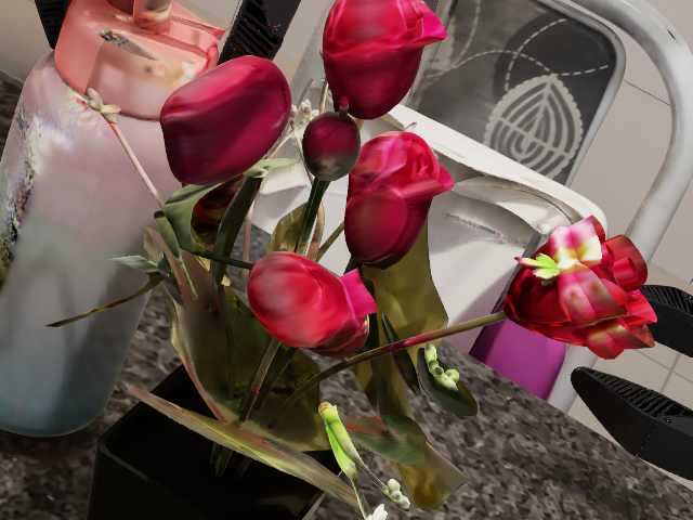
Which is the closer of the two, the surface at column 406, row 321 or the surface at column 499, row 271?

the surface at column 406, row 321

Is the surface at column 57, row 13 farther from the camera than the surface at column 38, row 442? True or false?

false

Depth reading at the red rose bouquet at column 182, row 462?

74 cm

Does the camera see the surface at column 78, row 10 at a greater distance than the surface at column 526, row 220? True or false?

false

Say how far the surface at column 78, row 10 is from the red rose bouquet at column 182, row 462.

24 cm

